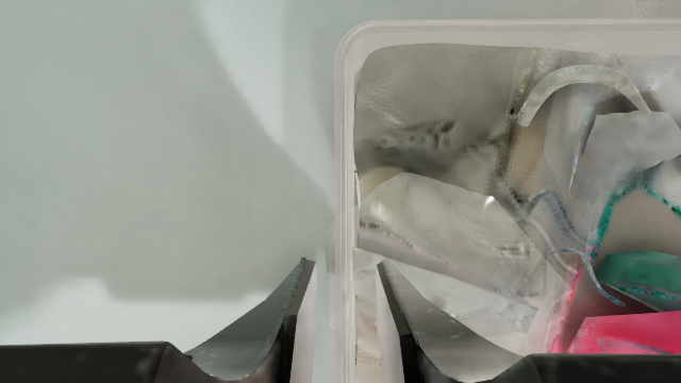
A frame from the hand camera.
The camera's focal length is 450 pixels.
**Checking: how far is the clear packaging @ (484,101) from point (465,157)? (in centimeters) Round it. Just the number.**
2

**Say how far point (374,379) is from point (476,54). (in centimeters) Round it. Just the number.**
12

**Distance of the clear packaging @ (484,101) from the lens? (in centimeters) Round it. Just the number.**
15

